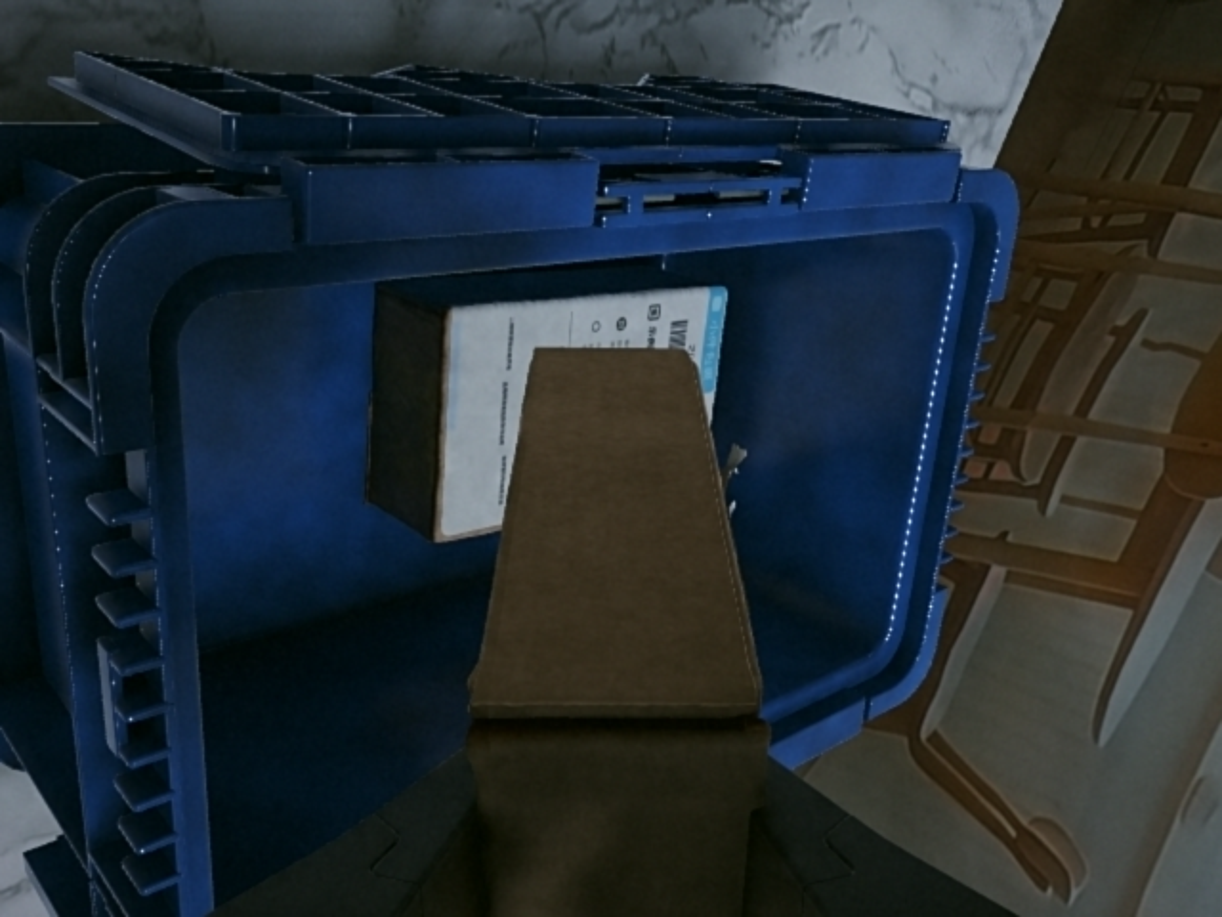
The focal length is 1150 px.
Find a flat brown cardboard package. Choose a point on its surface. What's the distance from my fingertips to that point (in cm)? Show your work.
Where the fingertips would meet: pixel (622, 749), depth ≈ 16.3 cm
Flat brown cardboard package: pixel (602, 786), depth ≈ 12.6 cm
Ahead = object depth - fingertip depth = 12.6 - 16.3 = -3.7 cm
Right of the fingertips ≈ -0.3 cm
Down from the fingertips ≈ -0.5 cm
Straight-line distance = √(ahead² + right² + down²) = √((-3.7)² + (-0.3)² + (-0.5)²) = 3.7 cm
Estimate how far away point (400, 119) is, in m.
0.25
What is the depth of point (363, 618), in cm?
42.0
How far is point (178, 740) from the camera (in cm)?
24.3
